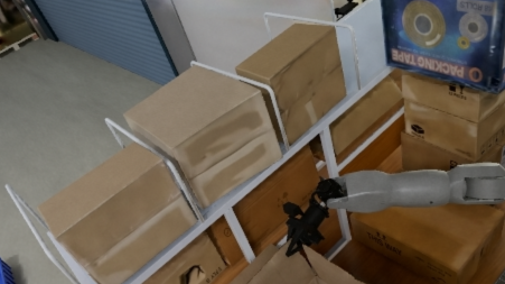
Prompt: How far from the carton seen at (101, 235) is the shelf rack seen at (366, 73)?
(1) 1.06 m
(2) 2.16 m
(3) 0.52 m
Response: (1)

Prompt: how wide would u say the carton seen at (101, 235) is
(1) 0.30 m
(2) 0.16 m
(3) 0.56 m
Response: (1)

